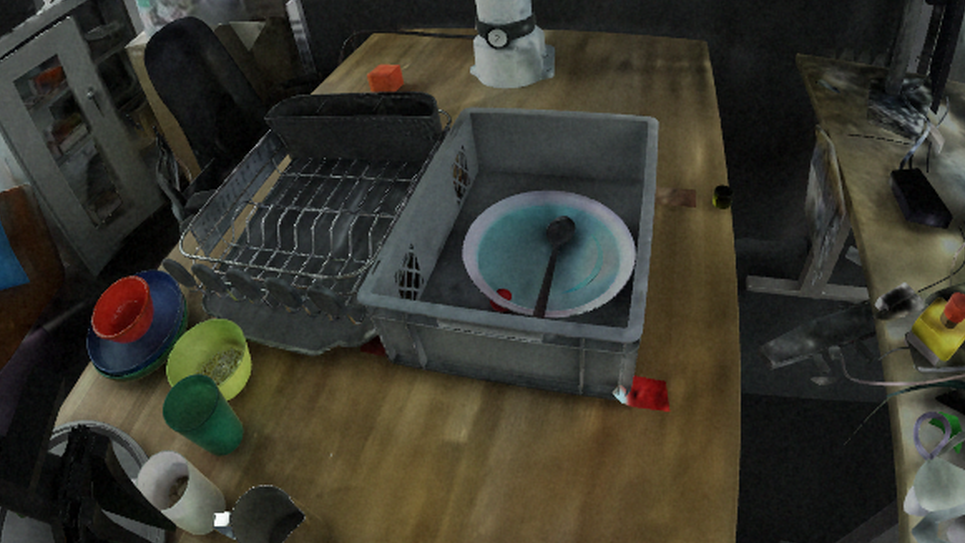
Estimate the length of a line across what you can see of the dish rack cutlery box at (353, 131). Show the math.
True size: about 10.8 cm
Edge pixels: (353, 92), (353, 158)
Apparent size = 158 - 92 = 66 px
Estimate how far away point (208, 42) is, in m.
1.278
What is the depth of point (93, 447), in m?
0.300
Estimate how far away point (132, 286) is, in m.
0.698
